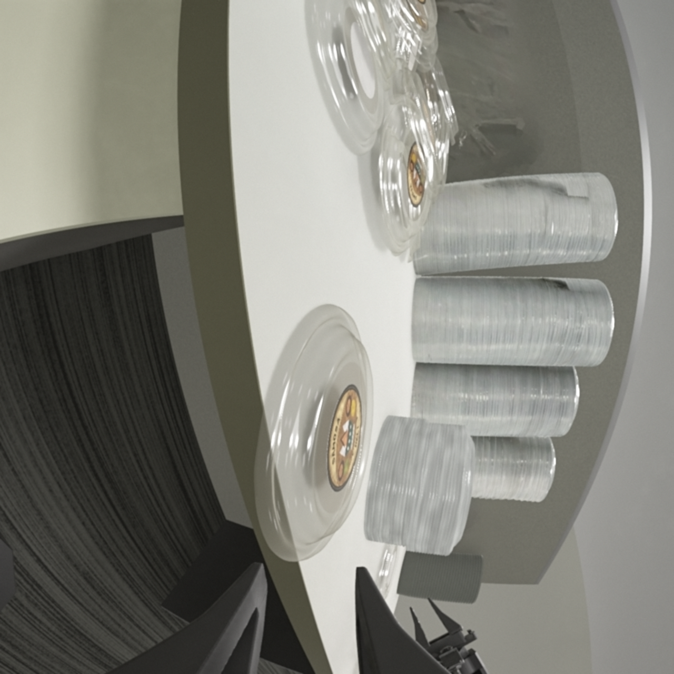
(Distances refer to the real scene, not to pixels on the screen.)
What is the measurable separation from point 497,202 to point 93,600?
1333 millimetres

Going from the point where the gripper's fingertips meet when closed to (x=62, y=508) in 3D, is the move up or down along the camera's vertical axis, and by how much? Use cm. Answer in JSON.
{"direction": "down", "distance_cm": 34.6}

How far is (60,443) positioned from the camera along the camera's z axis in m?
0.605

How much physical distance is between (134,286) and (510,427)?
96.2 centimetres

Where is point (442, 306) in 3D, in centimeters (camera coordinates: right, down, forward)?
(16.5, -4.9, 52.3)

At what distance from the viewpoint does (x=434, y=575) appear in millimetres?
786

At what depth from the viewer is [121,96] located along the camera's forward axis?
0.502ft

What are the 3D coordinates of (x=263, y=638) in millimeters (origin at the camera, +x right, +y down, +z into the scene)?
(-228, 929, 752)

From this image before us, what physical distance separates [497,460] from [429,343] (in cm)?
30.0

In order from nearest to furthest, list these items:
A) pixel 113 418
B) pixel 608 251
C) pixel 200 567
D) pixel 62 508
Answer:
pixel 608 251 < pixel 62 508 < pixel 113 418 < pixel 200 567

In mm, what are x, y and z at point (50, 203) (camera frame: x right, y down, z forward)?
(-153, -71, 129)

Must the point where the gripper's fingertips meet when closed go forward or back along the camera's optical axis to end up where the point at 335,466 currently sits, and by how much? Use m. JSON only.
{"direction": "forward", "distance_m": 0.084}

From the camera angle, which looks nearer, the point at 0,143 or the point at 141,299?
the point at 0,143

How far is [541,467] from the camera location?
570 millimetres

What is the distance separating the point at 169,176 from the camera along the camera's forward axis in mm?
210

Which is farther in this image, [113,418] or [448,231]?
[113,418]

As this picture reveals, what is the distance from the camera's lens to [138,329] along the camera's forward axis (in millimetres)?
855

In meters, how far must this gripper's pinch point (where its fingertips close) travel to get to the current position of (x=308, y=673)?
1.042

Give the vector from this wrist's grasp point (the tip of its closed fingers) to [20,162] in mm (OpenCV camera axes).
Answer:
(-152, -167, 12)

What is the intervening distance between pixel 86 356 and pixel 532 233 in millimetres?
964

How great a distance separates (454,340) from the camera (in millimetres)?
523

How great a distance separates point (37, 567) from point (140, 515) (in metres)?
0.381

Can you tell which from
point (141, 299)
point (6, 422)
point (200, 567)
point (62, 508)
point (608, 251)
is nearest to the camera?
point (608, 251)

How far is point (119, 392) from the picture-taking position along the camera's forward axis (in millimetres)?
791

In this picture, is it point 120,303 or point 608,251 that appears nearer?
point 608,251

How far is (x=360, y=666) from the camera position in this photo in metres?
0.066

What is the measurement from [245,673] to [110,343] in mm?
904
